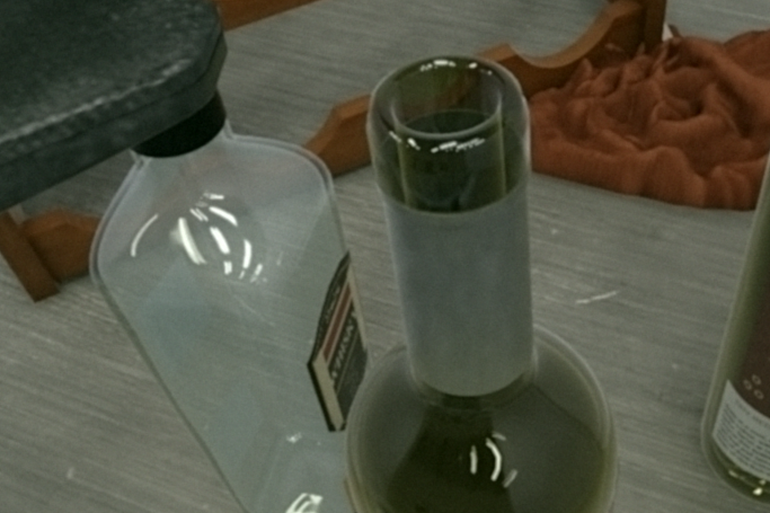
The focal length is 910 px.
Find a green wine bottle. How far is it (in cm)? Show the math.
Location: (525, 440)
Opposite edges: (345, 434), (589, 366)
Size in the image = √((589 − 345)² + (434 − 366)²) = 253 px
Physical size ≈ 6.5 cm
Distance = focal length × physical size ÷ size in the image = 910 × 6.5 ÷ 253 = 23.4 cm
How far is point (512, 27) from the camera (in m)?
0.656
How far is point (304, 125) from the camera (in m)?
0.606
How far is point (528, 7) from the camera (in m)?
0.670
